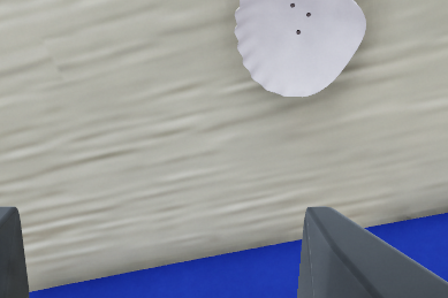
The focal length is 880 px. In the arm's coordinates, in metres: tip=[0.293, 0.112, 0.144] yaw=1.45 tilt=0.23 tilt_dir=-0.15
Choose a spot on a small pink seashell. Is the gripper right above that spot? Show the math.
Small pink seashell: pixel (295, 9)
Where the gripper would land: above the picture
Error right in the picture ≈ 0.023 m
Error up in the picture ≈ -0.017 m
Picture right, in the arm's axes = (cos(yaw), sin(yaw)) = (cos(1.45), sin(1.45)) = (0.121, 0.993)
Picture up, in the arm's axes = (-sin(yaw), cos(yaw)) = (-0.993, 0.121)
Move = error right × picture right + error up × picture up = 0.023 × (0.121, 0.993) + (-0.017) × (-0.993, 0.121) = (0.020, 0.021) m
Goal = tip + move = (0.293, 0.112) + (0.020, 0.021) = (0.313, 0.133) m
Distance to move = √(0.020² + 0.021²) = 0.029 m
Lined up (within 0.02 m)? 0.029 ≥ 0.02, so no
